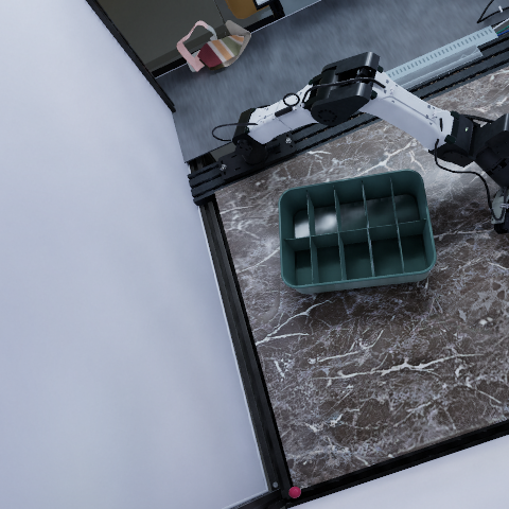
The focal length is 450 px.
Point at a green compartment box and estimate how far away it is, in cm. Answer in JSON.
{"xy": [389, 223], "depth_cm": 99.0}
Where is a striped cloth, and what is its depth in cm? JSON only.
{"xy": [223, 53], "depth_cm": 125.6}
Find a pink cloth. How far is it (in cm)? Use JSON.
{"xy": [197, 64], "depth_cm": 128.2}
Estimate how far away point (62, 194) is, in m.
0.585
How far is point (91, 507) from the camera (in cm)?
43.3
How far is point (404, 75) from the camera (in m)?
1.118
